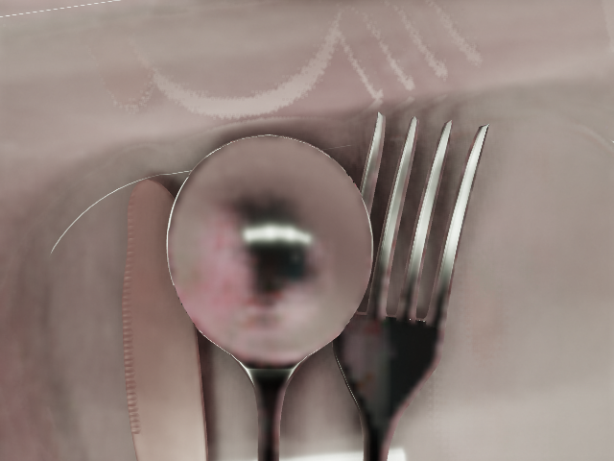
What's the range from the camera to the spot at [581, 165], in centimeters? 9.7 centimeters or so.
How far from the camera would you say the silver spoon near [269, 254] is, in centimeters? Looks like 9.6 centimeters.
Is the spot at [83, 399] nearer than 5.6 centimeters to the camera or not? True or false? false
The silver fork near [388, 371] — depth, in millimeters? I'd estimate 101 millimeters.
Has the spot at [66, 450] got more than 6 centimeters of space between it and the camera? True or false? true
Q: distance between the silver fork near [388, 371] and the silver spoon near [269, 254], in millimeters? About 34 millimeters, straight-line.
